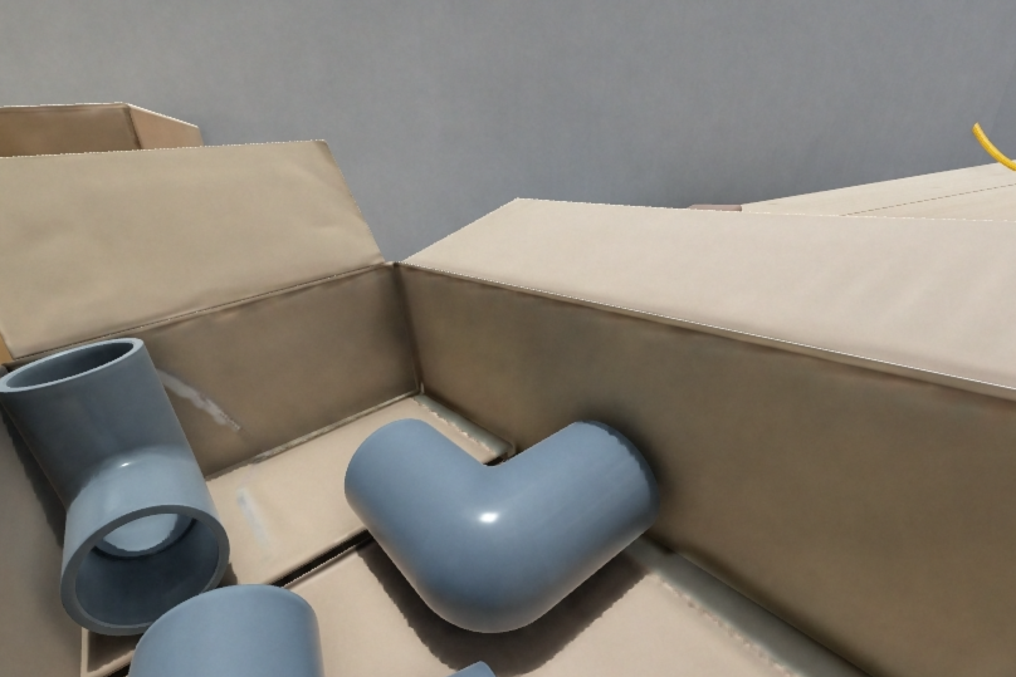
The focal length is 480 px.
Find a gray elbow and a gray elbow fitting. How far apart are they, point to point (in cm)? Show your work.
Gray elbow: pixel (145, 485), depth: about 9.1 cm
Gray elbow fitting: pixel (516, 523), depth: about 7.8 cm
Offset across the image: about 6.9 cm
Depth offset = 9.1 - 7.8 = 1.3 cm
Straight-line distance = sqrt(offset across the image^2 + depth offset^2) = sqrt(6.9^2 + 1.3^2) = 7.0 cm
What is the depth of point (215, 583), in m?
0.095
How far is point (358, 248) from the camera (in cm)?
15.2
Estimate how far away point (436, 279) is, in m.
0.135
